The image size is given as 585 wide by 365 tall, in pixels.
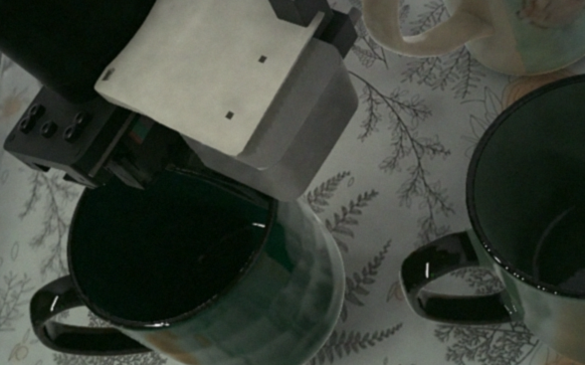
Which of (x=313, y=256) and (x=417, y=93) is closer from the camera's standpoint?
(x=313, y=256)

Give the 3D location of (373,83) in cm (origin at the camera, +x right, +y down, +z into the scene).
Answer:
(4.3, -5.2, 51.2)

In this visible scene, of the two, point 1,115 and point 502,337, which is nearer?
point 502,337

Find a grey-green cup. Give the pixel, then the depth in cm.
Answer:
(575,245), 42.1 cm

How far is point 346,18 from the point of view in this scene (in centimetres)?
28.8

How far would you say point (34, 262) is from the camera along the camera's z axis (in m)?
0.534

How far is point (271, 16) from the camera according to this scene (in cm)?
28.7

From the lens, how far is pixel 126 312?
1.279ft

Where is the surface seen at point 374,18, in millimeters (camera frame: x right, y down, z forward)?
(33, -66, 391)

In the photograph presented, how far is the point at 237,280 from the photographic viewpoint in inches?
13.30

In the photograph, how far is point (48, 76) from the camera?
31.9cm

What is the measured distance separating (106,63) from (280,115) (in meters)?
0.071

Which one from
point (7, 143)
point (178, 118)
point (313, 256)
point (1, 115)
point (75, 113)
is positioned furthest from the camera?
point (1, 115)

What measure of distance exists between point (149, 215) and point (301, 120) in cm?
16.1

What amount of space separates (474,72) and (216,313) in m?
0.218

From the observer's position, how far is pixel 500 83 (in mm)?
484

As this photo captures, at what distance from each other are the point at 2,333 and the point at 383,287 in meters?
0.210

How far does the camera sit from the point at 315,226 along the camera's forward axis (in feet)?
1.274
